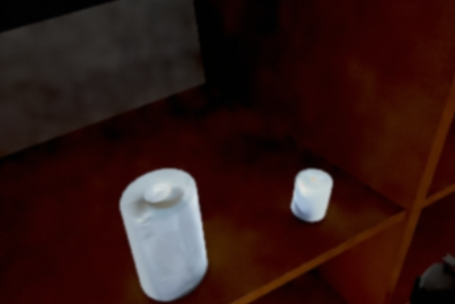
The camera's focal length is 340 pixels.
**3.4 centimeters wide hole, the white cylinder @ 305,203 pass or not
True or false?**
false

